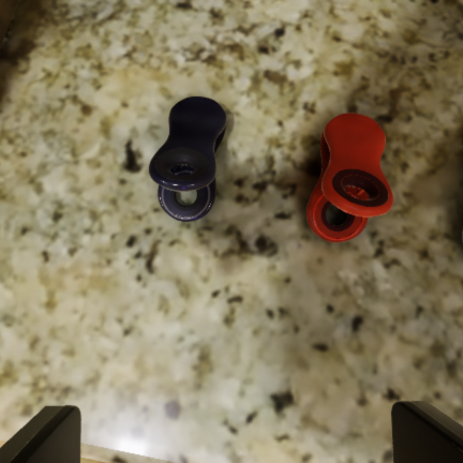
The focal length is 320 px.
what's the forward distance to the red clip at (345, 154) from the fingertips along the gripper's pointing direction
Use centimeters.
About 9.0 cm.
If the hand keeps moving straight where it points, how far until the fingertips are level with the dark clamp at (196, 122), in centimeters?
About 9.9 cm.
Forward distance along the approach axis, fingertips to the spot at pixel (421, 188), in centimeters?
About 11.3 cm.
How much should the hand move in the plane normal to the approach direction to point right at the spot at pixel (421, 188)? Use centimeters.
11.7 cm right; 7.7 cm up.
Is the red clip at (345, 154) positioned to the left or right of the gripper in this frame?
Right.
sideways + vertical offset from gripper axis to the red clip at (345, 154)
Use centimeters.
6.4 cm right; 9.0 cm up.
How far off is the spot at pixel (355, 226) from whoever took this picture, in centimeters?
About 17.6 cm.
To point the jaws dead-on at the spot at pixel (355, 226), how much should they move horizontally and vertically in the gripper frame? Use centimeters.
7.3 cm right; 5.4 cm up.
